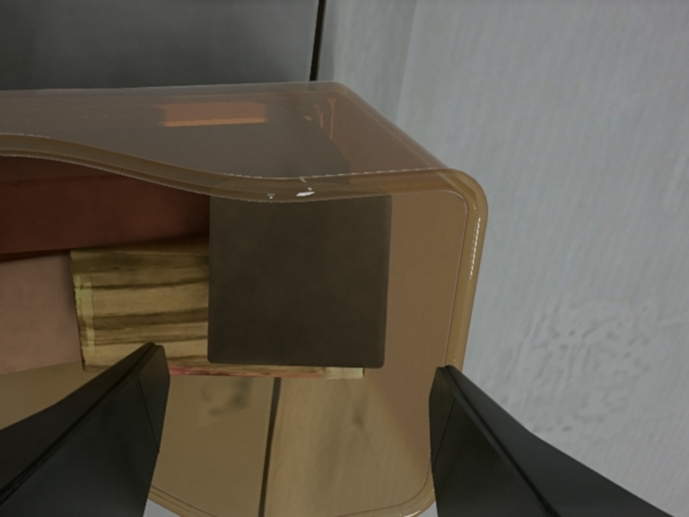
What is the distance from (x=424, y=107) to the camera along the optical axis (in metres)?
0.212

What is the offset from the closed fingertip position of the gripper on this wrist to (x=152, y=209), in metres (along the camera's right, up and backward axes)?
(-0.029, 0.024, -0.018)

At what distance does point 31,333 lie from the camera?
0.587 feet

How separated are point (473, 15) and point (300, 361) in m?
0.112

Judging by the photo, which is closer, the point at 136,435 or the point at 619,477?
the point at 136,435

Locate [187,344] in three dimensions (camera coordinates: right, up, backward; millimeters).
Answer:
(-32, -18, -166)

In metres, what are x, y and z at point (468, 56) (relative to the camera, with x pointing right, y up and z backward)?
(0.032, 0.052, -0.208)

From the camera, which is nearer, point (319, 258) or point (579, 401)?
point (319, 258)

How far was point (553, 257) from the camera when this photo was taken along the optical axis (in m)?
0.251

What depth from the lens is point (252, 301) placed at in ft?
0.425

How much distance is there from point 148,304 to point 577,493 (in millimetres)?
102

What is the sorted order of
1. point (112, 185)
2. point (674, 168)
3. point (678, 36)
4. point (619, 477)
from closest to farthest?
point (112, 185) → point (678, 36) → point (674, 168) → point (619, 477)

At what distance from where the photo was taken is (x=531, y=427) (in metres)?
0.289

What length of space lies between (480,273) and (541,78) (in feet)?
0.201

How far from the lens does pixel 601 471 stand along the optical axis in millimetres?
314

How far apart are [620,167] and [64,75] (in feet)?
0.518

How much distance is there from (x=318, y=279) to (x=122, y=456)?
0.040 metres

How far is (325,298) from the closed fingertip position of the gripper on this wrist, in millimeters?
13

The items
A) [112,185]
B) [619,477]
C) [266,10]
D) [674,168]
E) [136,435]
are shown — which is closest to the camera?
[136,435]

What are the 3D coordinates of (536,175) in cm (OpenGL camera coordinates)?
(5.5, 2.4, -23.3)

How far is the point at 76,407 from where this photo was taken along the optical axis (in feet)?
0.335

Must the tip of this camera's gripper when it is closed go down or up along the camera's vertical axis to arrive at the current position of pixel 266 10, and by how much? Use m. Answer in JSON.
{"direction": "up", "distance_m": 0.068}

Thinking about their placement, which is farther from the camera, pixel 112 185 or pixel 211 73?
pixel 211 73

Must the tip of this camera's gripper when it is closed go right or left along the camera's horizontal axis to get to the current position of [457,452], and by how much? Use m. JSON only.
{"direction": "right", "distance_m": 0.025}

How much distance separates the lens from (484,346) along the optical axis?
26.2cm

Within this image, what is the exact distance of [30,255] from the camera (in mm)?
171

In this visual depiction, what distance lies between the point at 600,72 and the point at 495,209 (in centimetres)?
4.7
